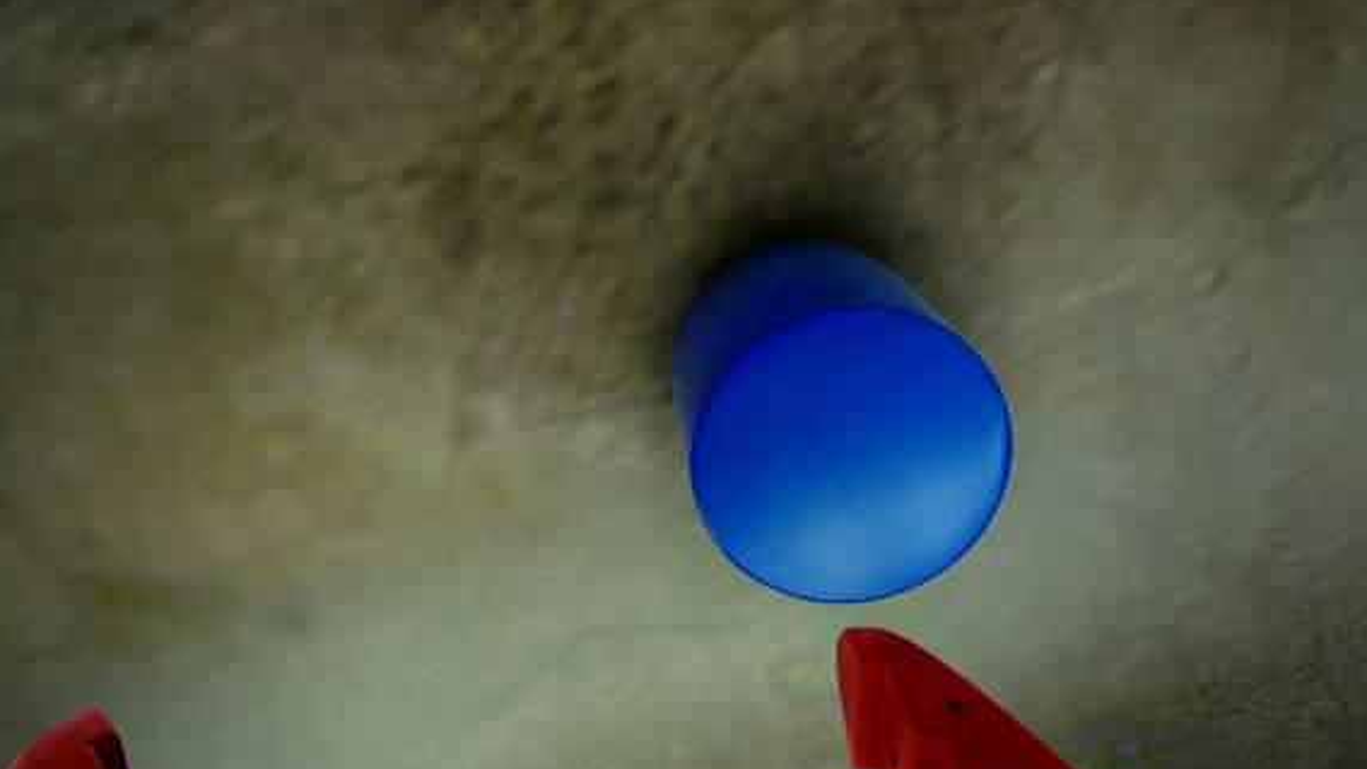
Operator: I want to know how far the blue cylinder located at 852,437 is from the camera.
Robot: approximately 13.0cm
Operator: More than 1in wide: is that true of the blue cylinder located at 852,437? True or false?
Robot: true
